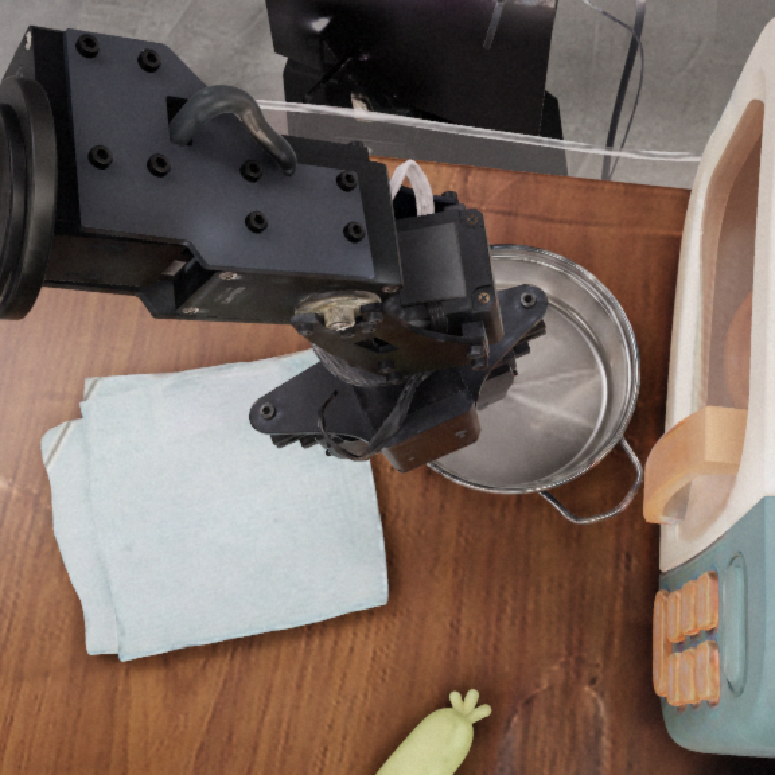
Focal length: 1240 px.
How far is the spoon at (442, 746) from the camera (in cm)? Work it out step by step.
Actual size ≈ 2.1 cm
Edges: (418, 725), (461, 763)
Apparent size = √((461 - 418)² + (763 - 725)²) = 57 px
Distance = focal length · actual size / apparent size = 1240 · 2.1 / 57 = 45.7 cm
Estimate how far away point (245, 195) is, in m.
0.266
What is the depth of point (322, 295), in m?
0.282
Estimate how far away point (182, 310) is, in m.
0.282
